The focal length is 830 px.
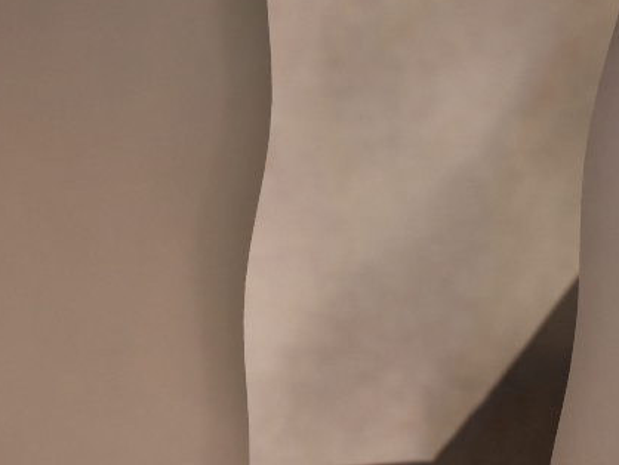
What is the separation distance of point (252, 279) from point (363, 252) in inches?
0.78

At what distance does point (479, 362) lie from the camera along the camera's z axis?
14.7cm

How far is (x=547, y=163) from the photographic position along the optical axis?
136 millimetres

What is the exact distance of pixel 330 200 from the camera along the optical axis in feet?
0.46

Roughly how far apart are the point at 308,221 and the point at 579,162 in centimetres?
4.6

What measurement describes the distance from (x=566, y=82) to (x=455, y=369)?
53mm

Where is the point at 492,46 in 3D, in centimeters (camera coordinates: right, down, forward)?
(3.0, -3.0, 13.3)

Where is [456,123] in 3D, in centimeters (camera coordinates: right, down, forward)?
(2.4, -1.8, 13.7)

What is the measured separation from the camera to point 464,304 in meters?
0.14

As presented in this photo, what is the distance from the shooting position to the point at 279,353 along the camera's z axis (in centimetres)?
15.0

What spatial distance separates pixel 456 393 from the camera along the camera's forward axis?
0.489 ft

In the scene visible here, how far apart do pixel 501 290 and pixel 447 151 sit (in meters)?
0.03

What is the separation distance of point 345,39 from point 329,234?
3.3 cm

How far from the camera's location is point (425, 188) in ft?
0.46

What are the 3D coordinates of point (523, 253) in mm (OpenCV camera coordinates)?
(36, 4, 140)

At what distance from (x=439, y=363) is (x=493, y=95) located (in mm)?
48

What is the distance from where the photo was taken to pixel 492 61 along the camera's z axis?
0.13m

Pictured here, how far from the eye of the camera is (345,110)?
5.40 inches
